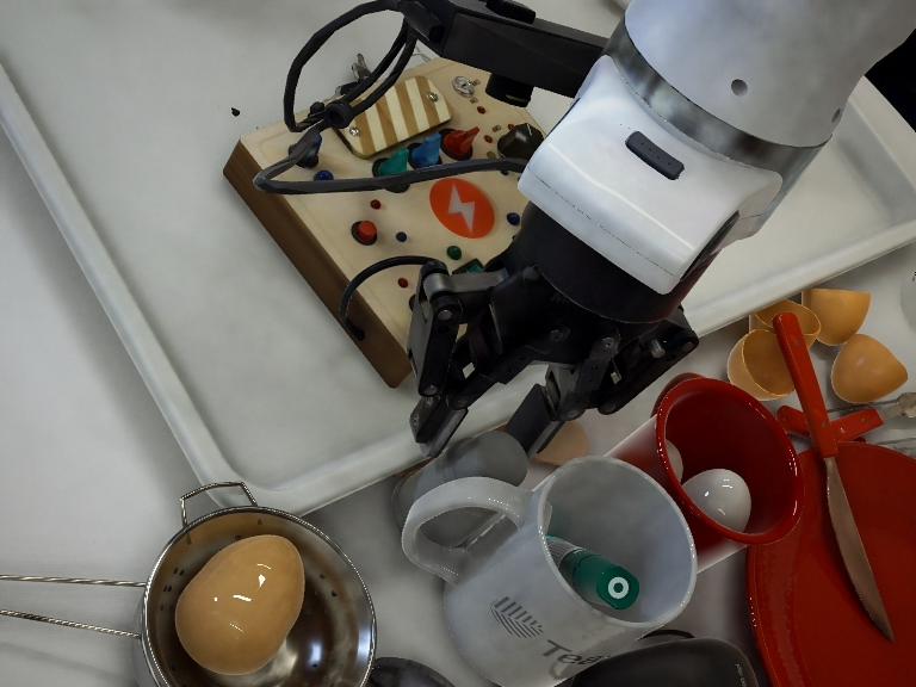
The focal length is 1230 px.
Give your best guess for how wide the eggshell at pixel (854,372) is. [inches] About 1.7 inches
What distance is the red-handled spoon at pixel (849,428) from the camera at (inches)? About 30.6 inches
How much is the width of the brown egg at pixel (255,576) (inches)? About 2.4 inches
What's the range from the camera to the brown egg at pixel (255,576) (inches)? About 19.6 inches
